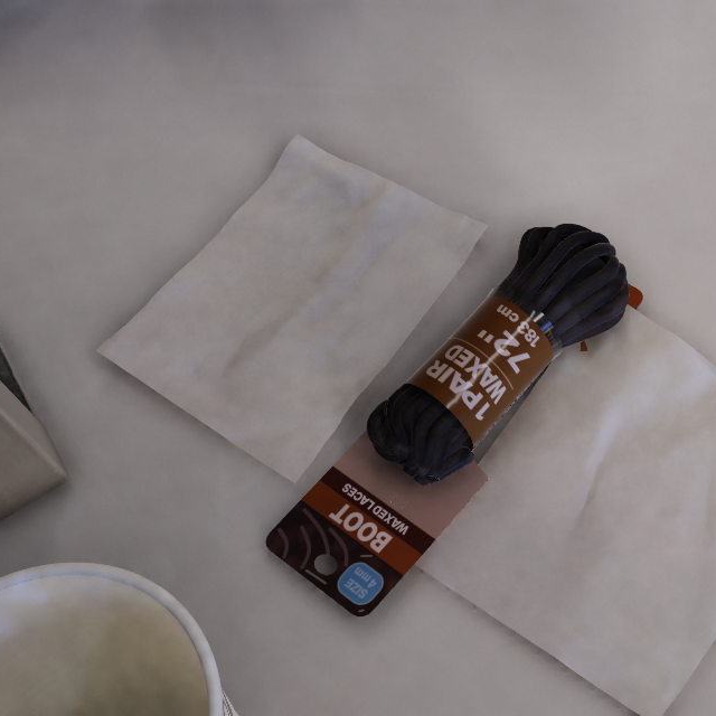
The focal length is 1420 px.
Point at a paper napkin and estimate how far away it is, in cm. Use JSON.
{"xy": [322, 320], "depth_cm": 50.7}
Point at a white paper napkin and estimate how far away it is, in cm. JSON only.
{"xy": [625, 546], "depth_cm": 44.7}
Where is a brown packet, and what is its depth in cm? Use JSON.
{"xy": [355, 502], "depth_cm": 46.8}
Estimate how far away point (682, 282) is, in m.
0.50
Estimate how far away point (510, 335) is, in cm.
46.3
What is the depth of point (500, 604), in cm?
44.3
